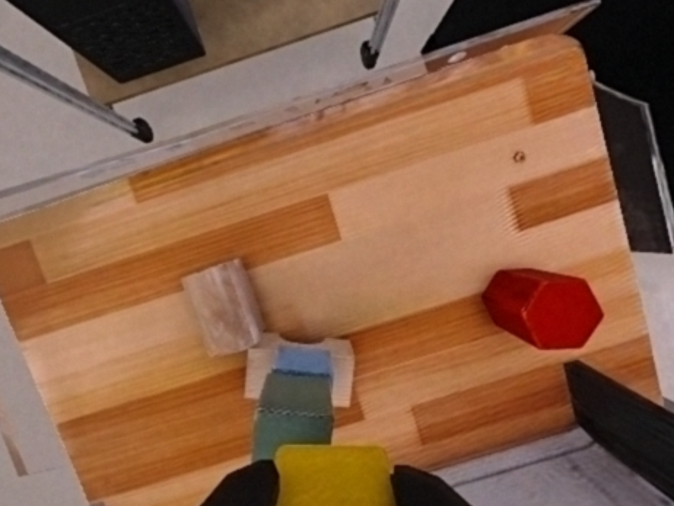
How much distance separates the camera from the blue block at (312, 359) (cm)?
16.0
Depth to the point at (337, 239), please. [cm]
20.0
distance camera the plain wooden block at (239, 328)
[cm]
16.9
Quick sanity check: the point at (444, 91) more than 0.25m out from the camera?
no
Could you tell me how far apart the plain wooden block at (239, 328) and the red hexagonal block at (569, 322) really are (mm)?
173
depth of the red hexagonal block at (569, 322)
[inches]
6.8
